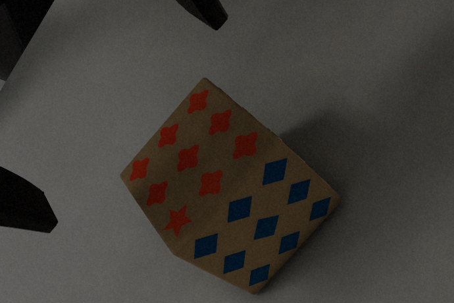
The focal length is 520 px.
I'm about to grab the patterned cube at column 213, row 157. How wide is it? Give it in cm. 7.7 cm.
